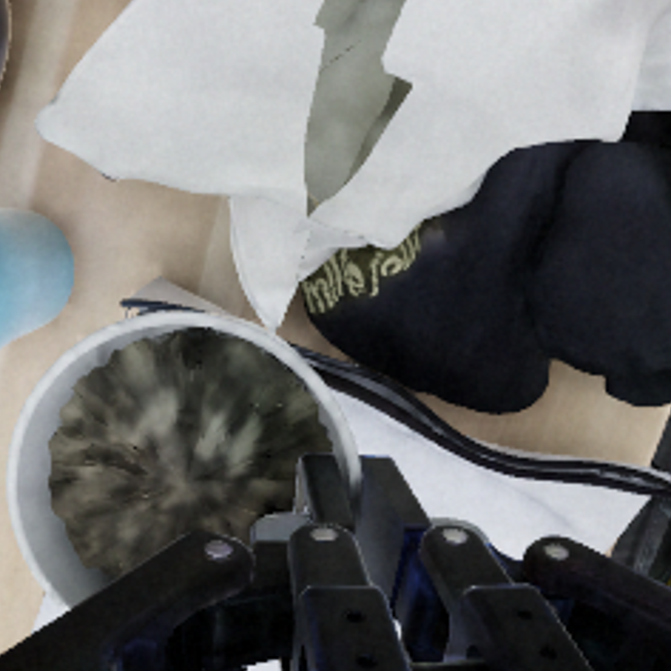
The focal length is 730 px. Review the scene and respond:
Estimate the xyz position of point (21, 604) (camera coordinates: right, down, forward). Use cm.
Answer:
(-20.6, 17.6, 42.5)

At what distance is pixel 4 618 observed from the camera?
0.43 m

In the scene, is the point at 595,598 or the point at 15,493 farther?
the point at 15,493

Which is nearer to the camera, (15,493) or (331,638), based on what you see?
(331,638)

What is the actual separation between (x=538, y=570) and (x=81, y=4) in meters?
0.38

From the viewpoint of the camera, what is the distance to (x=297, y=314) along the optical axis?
1.308 ft

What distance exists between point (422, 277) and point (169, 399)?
21.4cm

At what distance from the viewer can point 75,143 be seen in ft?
0.83

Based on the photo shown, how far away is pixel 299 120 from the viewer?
23.4cm

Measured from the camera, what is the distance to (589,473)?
347 mm

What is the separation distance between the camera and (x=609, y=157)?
1.034 ft

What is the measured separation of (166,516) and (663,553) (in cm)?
43.4

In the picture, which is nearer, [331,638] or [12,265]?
[331,638]

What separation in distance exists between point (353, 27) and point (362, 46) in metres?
0.01

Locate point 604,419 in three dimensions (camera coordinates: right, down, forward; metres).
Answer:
(0.160, 0.045, 0.411)

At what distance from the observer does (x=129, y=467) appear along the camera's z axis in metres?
0.17

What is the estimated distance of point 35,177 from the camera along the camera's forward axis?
1.256ft

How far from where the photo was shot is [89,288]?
0.39m

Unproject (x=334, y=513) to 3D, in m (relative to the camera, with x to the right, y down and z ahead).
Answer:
(0.000, 0.033, 0.134)

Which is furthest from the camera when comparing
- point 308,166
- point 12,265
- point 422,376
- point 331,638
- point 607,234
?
point 422,376

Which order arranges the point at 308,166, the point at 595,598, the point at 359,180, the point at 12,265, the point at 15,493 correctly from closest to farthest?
the point at 595,598 < the point at 15,493 < the point at 359,180 < the point at 12,265 < the point at 308,166

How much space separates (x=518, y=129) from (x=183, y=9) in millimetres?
117
